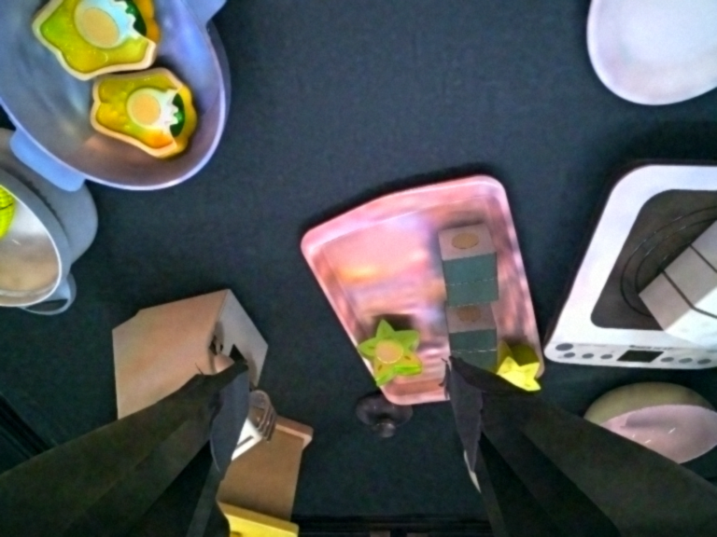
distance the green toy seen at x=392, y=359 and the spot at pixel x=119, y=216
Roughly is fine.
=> 24 cm
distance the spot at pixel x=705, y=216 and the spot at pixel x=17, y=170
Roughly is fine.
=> 42 cm
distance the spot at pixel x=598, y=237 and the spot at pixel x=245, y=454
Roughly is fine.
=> 37 cm
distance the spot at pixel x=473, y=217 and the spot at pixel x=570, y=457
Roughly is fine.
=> 25 cm
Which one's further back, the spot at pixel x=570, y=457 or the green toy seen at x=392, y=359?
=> the green toy seen at x=392, y=359
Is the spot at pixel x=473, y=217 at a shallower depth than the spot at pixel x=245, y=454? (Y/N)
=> Y
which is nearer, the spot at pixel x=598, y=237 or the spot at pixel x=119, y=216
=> the spot at pixel x=598, y=237
